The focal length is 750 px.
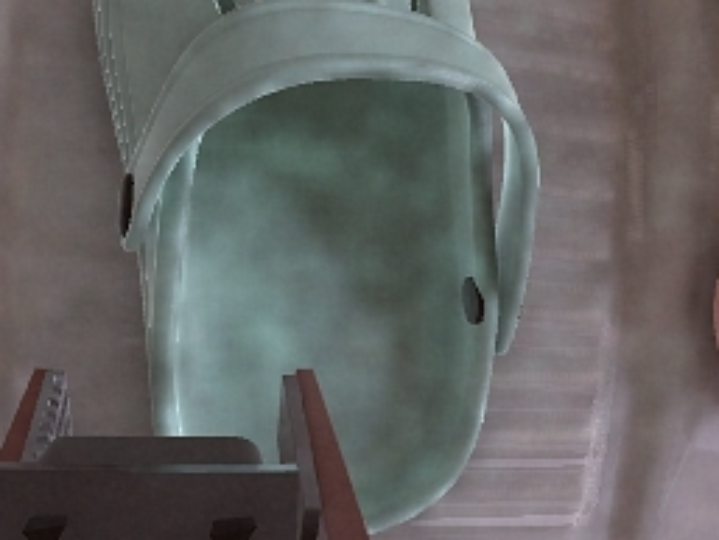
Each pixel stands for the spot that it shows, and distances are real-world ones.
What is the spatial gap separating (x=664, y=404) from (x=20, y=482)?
0.243m

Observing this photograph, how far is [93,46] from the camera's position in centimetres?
21.2

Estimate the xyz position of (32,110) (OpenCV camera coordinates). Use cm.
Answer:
(-9.7, -5.0, 20.8)

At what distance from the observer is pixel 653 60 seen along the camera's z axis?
0.254 m

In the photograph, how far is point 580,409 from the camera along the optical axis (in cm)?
25.2

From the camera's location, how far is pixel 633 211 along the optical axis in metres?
0.256

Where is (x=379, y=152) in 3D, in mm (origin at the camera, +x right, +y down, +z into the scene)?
(6, -34, 216)

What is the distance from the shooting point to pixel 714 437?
0.847 feet

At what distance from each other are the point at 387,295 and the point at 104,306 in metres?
0.083

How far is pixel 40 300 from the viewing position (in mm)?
209

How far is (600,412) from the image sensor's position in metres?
0.254

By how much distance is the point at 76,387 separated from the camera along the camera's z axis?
21.4 centimetres

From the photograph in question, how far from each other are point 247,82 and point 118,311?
0.361ft

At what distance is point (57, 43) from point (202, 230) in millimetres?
76

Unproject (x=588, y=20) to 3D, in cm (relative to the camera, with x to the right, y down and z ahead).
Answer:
(8.2, -8.5, 24.6)

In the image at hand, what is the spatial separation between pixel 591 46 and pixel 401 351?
0.127m

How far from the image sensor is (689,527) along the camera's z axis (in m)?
0.261
